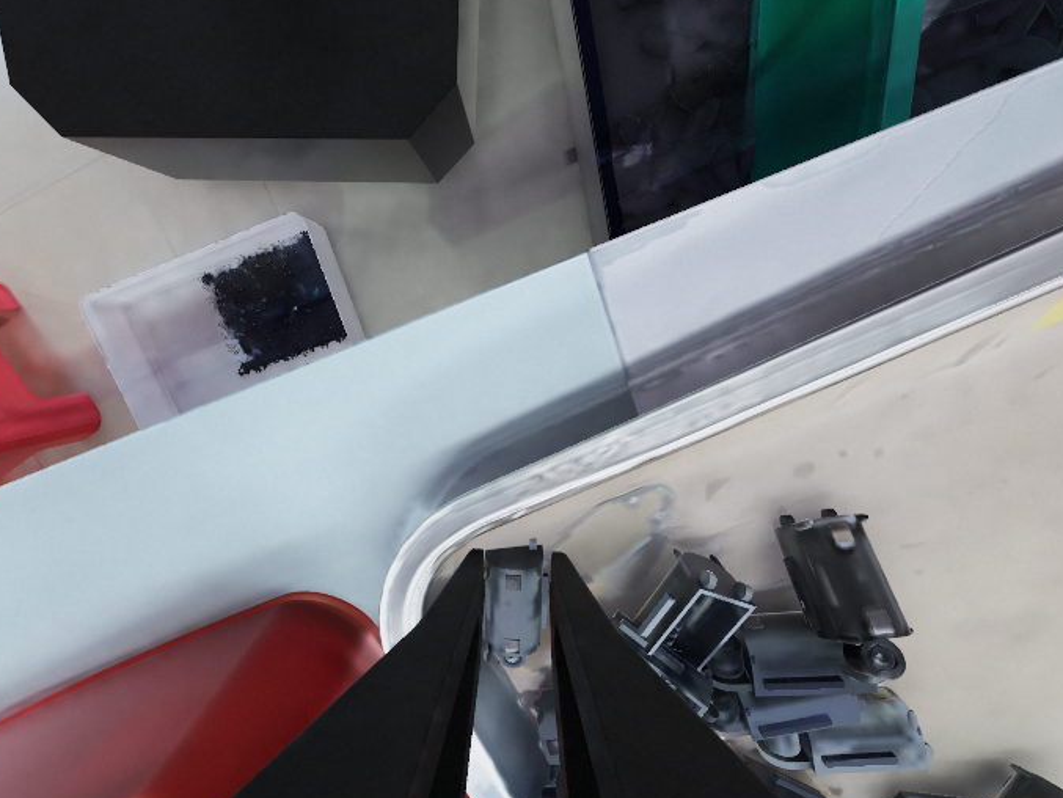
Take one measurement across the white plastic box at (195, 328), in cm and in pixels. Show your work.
True size ≈ 50.6 cm
Edge pixels: (106, 364), (340, 270)
Apparent size = √((340 − 106)² + (364 − 270)²) = 252 px
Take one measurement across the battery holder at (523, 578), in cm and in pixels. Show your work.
True size ≈ 3.3 cm
Edge pixels: (516, 547), (516, 667)
Apparent size = 667 − 547 = 120 px
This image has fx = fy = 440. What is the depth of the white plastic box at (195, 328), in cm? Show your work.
Distance = focal length × true size / apparent size = 440 × 50.6 / 252 = 88.3 cm
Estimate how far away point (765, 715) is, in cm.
10.8
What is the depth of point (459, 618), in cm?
7.4
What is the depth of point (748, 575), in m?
0.12
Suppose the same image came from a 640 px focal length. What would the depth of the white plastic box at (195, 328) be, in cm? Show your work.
Distance = focal length × true size / apparent size = 640 × 50.6 / 252 = 128.5 cm
